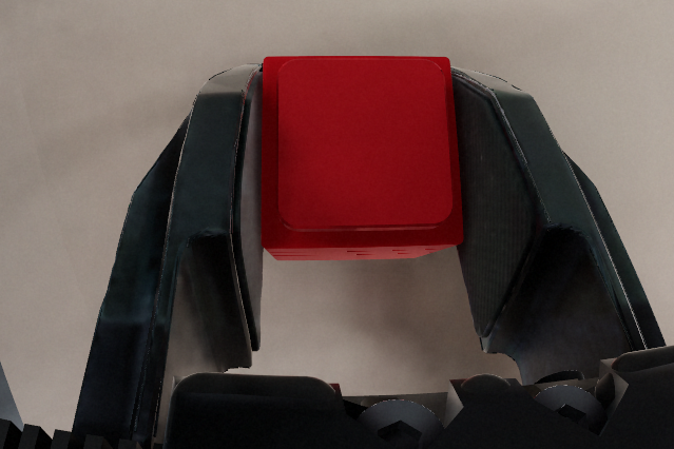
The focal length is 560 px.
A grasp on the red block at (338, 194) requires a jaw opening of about 1.2 inches.
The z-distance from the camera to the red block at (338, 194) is 3.2 inches.
